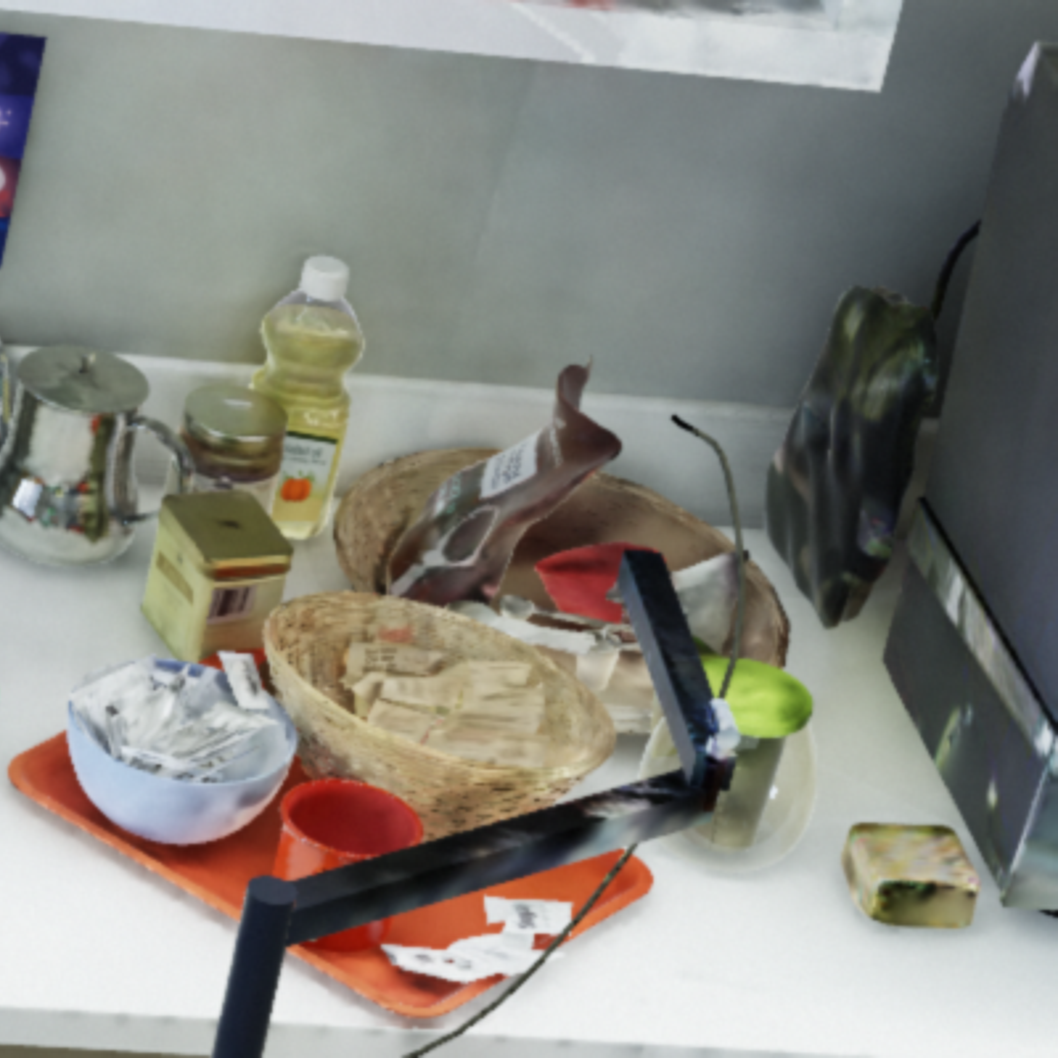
Give me the width of the blue bowl at column 189, row 752, please.
~0.15 meters
What's the camera's distance to the blue bowl at column 189, row 752?
~4.31 meters
